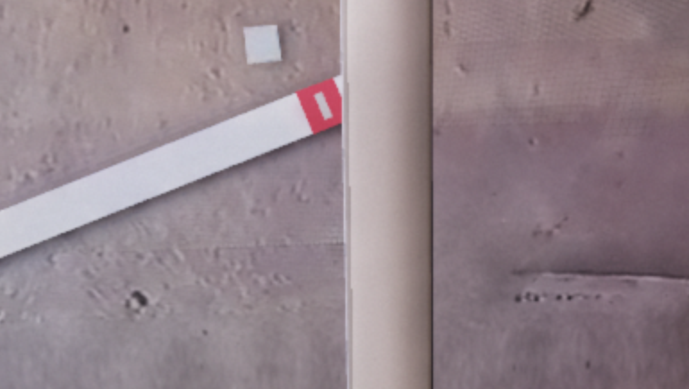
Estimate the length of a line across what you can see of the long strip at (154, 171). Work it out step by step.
True size ≈ 6.2 cm
Edges: (147, 152), (164, 193)
Size in the image = sqrt((164 - 147)^2 + (193 - 152)^2) = 44 px
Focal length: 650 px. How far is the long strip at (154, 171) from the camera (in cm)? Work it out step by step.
Depth = focal length * true size / size in the image = 650 * 6.2 / 44 = 91.6 cm
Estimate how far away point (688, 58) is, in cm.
95.7
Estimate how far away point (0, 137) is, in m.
0.924
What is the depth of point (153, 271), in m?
0.962
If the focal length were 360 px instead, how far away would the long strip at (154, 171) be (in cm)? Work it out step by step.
Depth = focal length * true size / size in the image = 360 * 6.2 / 44 = 50.7 cm
